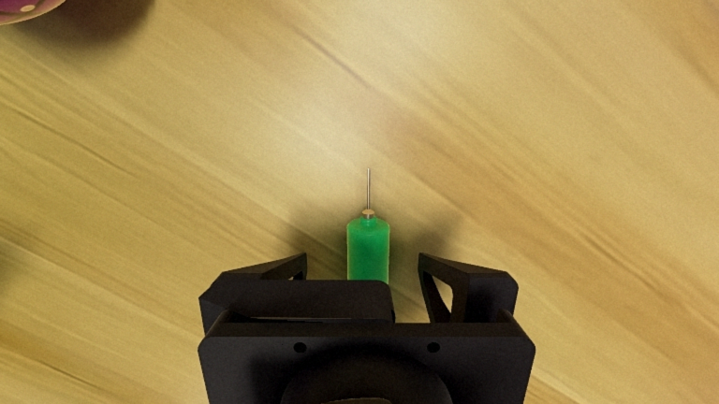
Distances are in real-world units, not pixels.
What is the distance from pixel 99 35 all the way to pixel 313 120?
5.40 inches

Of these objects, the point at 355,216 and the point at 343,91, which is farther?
the point at 355,216

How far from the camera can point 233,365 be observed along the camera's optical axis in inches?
3.31

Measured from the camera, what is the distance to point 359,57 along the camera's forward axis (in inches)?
6.67

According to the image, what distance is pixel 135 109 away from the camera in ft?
0.592

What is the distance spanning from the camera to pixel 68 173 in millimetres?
194

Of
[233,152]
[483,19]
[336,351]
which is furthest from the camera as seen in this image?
[233,152]

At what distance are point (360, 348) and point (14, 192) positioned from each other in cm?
28.2

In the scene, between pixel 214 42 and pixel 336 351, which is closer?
pixel 336 351

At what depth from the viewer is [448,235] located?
0.206 meters

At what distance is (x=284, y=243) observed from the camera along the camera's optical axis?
8.24 inches

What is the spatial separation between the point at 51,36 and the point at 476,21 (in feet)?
0.846

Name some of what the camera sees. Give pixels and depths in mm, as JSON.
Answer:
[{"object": "green hand pump", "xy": [363, 251], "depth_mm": 177}]

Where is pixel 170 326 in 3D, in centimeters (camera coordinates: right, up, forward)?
(-16.2, -10.7, 23.5)

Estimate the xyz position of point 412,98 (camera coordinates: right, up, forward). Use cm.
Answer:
(3.4, 6.7, 17.6)

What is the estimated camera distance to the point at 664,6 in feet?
0.523

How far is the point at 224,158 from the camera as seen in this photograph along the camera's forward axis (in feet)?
0.622

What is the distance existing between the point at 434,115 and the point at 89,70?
222 mm
